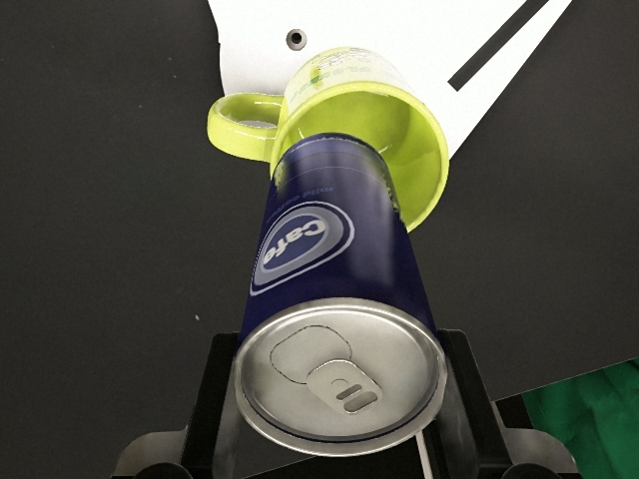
The image puts the dark blue can at <319, 296> at a depth of 11 cm.
From the lens, pixel <41, 227> is about 38 cm away.
Measured from the camera, pixel <354, 112> is 31 cm away.
The range from the camera to pixel <485, 333> is 44 cm.
The camera sees pixel <625, 230> at a depth of 39 cm.
